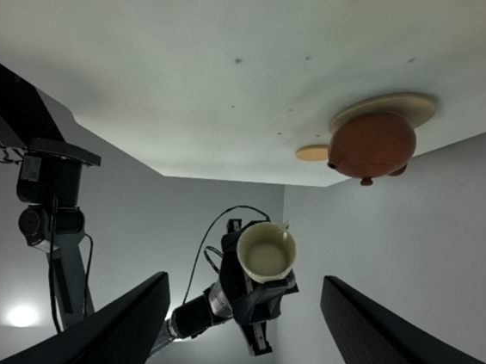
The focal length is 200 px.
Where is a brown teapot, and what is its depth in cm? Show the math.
Location: (367, 130)
Opposite edges: (371, 163), (373, 111)
Size in pixels = √((373 - 371)² + (163 - 111)²) = 52 px
True size ≈ 5.7 cm
Distance from the camera = focal length × true size / size in pixels = 200 × 5.7 / 52 = 21.9 cm
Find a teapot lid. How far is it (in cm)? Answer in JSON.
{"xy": [362, 171], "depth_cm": 22.6}
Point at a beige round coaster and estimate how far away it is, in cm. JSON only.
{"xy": [421, 107], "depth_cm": 20.6}
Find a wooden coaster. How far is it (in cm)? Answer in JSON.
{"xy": [320, 151], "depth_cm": 34.8}
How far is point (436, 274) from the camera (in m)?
0.316
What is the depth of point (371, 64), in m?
0.164
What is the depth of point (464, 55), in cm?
15.0
